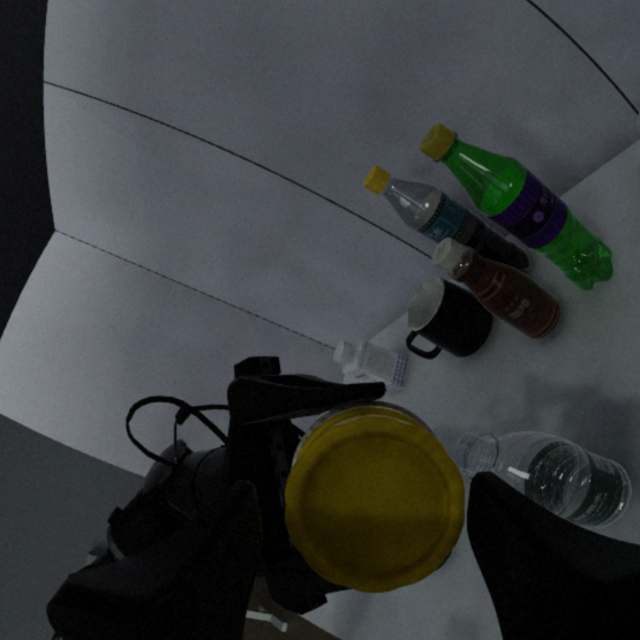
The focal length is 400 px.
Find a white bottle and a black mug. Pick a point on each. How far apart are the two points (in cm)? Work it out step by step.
White bottle: at (370, 355), depth ≈ 66.6 cm
Black mug: at (451, 314), depth ≈ 50.1 cm
Gap across the image ≈ 11.6 cm
Depth gap = 66.6 - 50.1 = 16.5 cm
Total distance = √(gap across the image² + depth gap²) = √(11.6² + 16.5²) = 20.2 cm
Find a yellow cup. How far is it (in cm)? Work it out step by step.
Position in the image: (378, 531)
Edge pixels: (284, 496), (464, 496)
Span in pixels = 464 - 284 = 180 px
Physical span ≈ 4.8 cm
Distance from the camera = focal length · physical span / span in pixels = 400 · 4.8 / 180 = 10.7 cm
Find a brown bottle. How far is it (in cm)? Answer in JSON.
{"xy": [506, 294], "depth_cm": 38.4}
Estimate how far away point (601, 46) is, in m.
0.28
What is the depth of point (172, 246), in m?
0.71
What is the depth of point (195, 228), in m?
0.66
